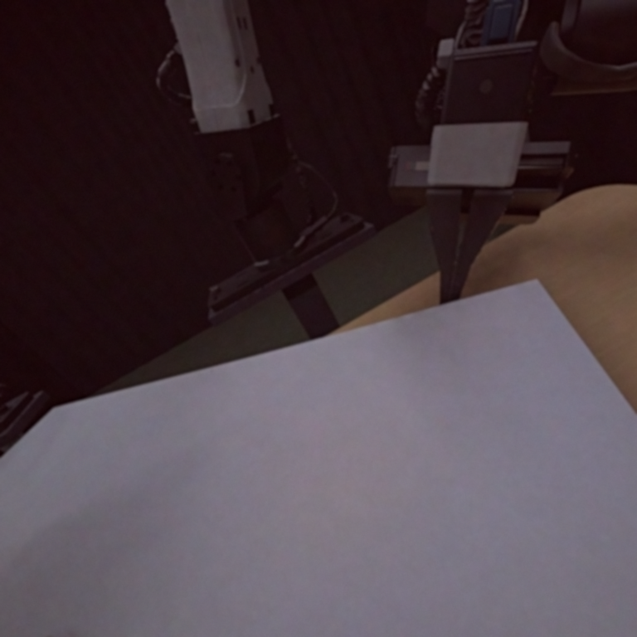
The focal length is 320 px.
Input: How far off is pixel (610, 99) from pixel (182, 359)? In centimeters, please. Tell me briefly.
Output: The estimated distance from pixel (610, 99) to pixel (182, 359) is 215.1 cm.
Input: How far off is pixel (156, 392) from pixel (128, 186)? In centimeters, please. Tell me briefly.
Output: The estimated distance from pixel (156, 392) to pixel (128, 186) is 184.4 cm.
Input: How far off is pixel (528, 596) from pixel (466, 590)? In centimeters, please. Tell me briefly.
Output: The estimated distance from pixel (528, 596) to pixel (466, 590) is 1.6 cm.
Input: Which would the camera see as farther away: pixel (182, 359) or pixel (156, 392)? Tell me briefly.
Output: Checking pixel (182, 359) against pixel (156, 392), the farther from the camera turns out to be pixel (182, 359).
